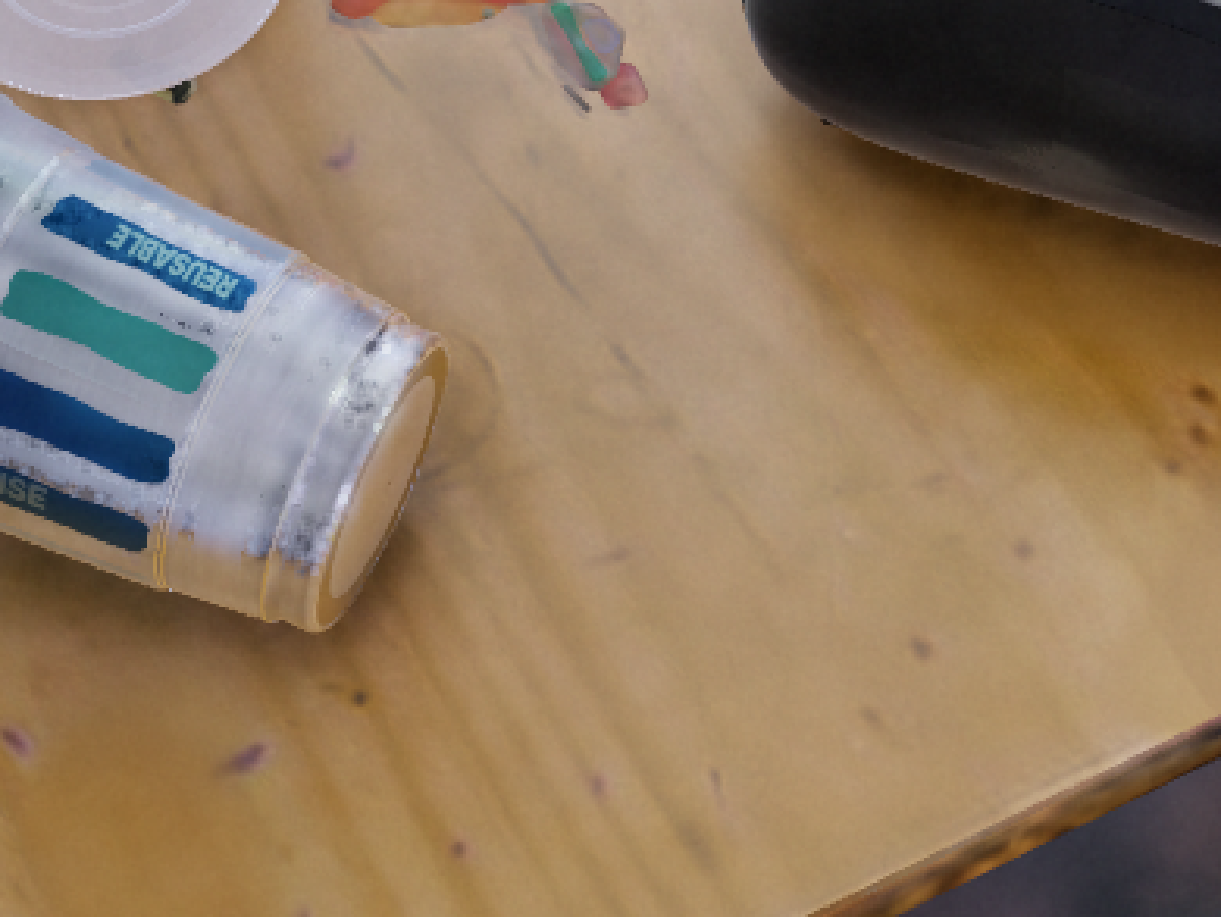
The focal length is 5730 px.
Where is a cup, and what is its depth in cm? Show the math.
Location: (117, 364)
Edge pixels: (8, 534), (179, 194)
Apparent span = √((179 - 8)² + (534 - 194)²) = 381 px
Real span ≈ 7.7 cm
Distance = focal length × real span / apparent span = 5730 × 7.7 / 381 = 115.8 cm
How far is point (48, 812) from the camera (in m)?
1.158
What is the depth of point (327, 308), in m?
1.150
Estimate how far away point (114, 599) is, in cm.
118.7
